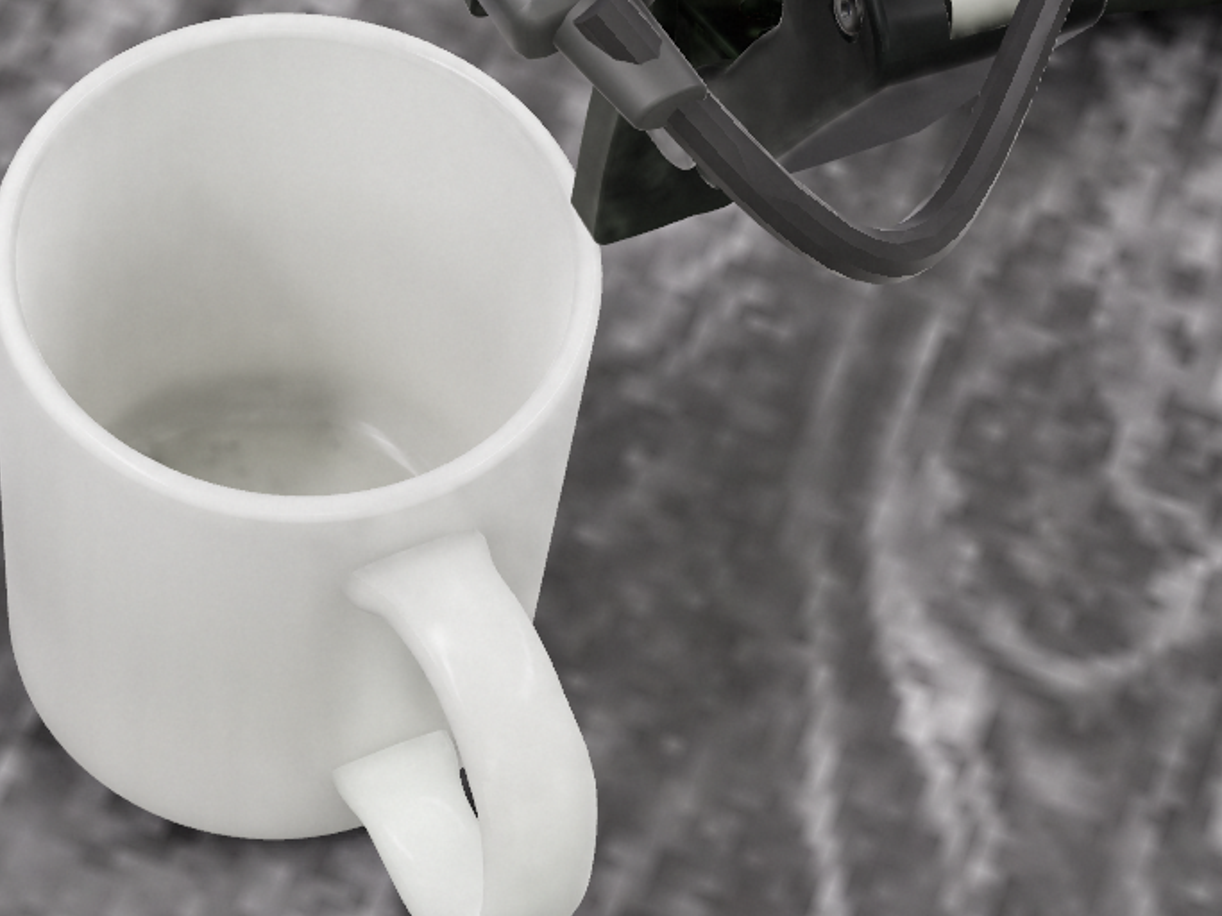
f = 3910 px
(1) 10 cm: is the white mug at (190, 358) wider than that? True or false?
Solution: False.
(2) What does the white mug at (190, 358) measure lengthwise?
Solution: ~12.0 cm.
